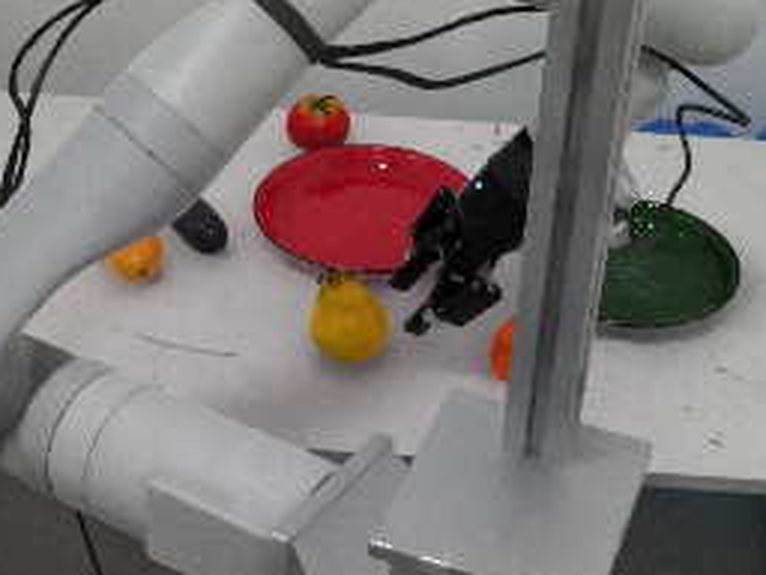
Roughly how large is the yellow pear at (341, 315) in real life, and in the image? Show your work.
True size ≈ 8.1 cm
Endpoints: (320, 289), (373, 356)
Size in the image = sqrt((373 - 320)^2 + (356 - 289)^2) = 85 px
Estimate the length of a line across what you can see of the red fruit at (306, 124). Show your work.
True size ≈ 7.5 cm
Endpoints: (284, 124), (349, 124)
Size in the image = 349 - 284 = 65 px
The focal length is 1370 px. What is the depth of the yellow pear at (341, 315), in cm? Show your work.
Distance = focal length * true size / size in the image = 1370 * 8.1 / 85 = 130.6 cm
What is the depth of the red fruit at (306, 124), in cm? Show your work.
Distance = focal length * true size / size in the image = 1370 * 7.5 / 65 = 158.1 cm
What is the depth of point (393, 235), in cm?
147.8
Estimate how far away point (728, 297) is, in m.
1.381
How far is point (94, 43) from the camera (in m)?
1.907
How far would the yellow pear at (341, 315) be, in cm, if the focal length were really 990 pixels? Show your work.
Distance = focal length * true size / size in the image = 990 * 8.1 / 85 = 94.3 cm
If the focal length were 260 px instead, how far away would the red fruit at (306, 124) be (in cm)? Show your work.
Distance = focal length * true size / size in the image = 260 * 7.5 / 65 = 30.0 cm
